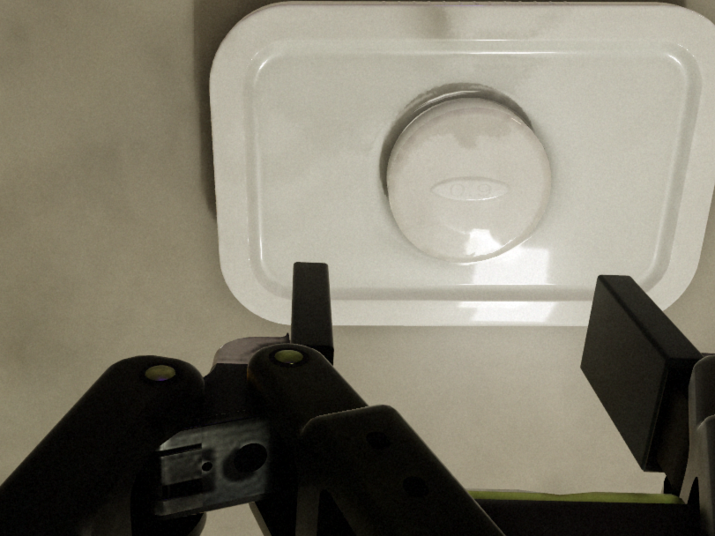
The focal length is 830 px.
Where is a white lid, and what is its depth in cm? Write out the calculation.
Position in the image: (548, 141)
Opposite edges: (472, 1), (472, 326)
Size in the image = 326 - 1 = 325 px
True size ~ 10.5 cm
Depth = focal length * true size / size in the image = 830 * 10.5 / 325 = 26.8 cm
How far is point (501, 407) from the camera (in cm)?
33.6
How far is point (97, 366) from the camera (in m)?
0.328
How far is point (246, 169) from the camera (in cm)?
26.0
